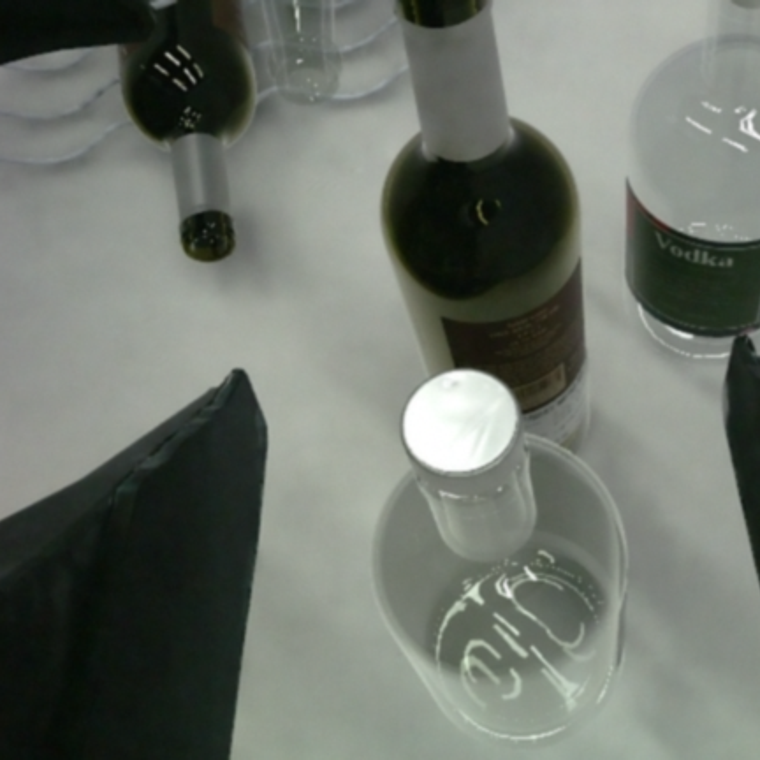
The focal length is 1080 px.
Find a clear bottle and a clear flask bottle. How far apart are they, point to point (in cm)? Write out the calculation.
Clear bottle: at (711, 180), depth: about 43.8 cm
Clear flask bottle: at (493, 572), depth: about 34.6 cm
Difference across the image: about 16.7 cm
Depth difference = 43.8 - 34.6 = 9.2 cm
Distance = sqrt(difference across the image^2 + depth difference^2) = sqrt(16.7^2 + 9.2^2) = 19.1 cm
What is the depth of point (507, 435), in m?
0.288
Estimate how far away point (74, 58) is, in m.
0.692
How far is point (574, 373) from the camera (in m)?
0.467
